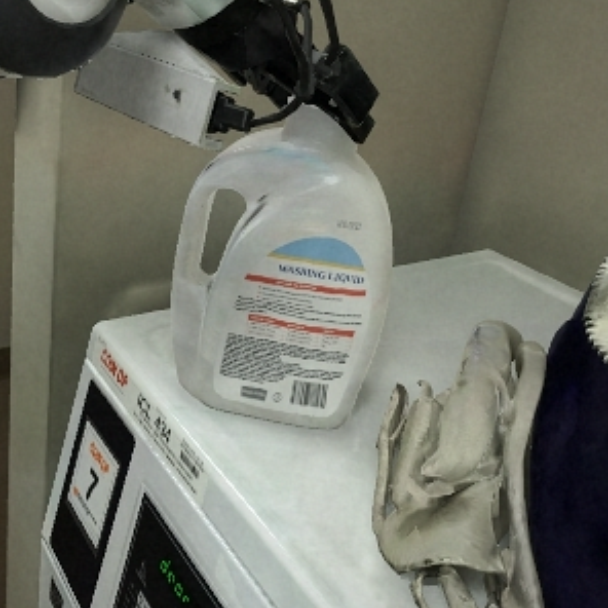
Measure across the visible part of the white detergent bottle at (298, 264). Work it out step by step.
True size: about 18.0 cm
Opposite edges: (179, 241), (390, 283)
Size in the image = sqrt((390 - 179)^2 + (283 - 241)^2) = 215 px
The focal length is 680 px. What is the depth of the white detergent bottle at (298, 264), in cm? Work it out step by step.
Depth = focal length * true size / size in the image = 680 * 18.0 / 215 = 56.9 cm
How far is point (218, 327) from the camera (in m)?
0.56
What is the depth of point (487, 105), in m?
1.18
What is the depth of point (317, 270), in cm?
53.5
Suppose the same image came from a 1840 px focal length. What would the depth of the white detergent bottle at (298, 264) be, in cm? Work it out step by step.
Depth = focal length * true size / size in the image = 1840 * 18.0 / 215 = 154.0 cm
